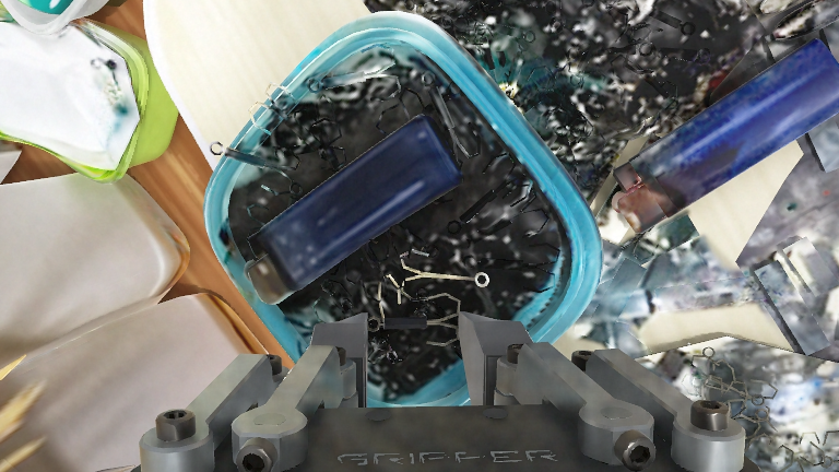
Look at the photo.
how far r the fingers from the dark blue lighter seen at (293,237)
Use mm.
About 45 mm.

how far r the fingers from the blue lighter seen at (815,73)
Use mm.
About 146 mm.

